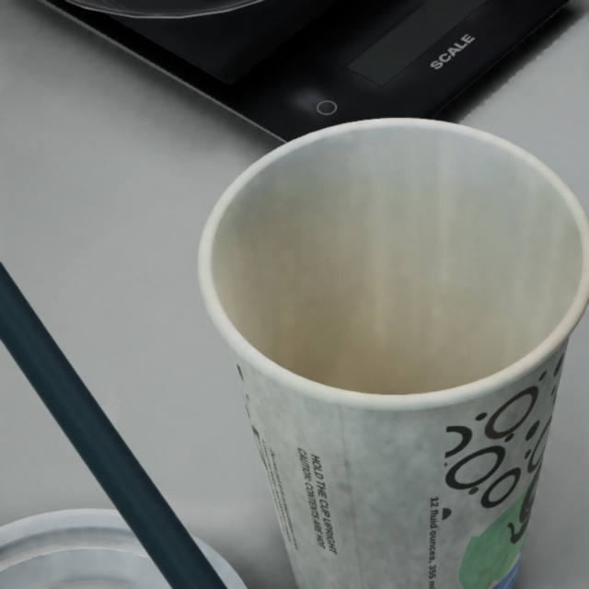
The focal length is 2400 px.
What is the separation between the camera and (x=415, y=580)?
1.866 feet

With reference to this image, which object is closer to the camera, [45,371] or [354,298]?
[45,371]

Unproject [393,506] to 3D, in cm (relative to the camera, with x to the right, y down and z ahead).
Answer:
(2.2, 4.8, 54.2)

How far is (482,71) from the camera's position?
2.369 ft

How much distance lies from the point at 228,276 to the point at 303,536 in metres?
0.07

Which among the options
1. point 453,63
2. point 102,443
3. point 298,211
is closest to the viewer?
point 102,443

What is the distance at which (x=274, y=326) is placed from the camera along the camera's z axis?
0.58 metres

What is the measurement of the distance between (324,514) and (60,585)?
0.310ft

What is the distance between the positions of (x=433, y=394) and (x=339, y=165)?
0.272 ft

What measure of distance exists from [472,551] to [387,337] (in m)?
0.07

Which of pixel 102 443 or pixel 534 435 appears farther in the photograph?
pixel 534 435

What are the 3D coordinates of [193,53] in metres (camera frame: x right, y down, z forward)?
(-0.030, -0.072, 0.717)

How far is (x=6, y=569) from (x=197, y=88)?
181 millimetres

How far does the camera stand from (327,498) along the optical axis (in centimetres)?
54.7

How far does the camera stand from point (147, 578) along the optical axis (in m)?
0.61

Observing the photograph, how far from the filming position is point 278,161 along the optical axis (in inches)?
21.91

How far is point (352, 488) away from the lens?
21.21 inches

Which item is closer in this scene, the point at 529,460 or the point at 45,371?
the point at 45,371

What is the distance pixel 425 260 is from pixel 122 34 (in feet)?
0.62

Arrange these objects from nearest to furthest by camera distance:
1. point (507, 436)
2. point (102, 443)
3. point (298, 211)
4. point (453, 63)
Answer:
1. point (102, 443)
2. point (507, 436)
3. point (298, 211)
4. point (453, 63)

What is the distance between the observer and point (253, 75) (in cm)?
72.5

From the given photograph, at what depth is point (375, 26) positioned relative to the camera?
2.420 feet

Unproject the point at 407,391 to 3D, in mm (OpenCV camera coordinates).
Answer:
(29, 25, 617)
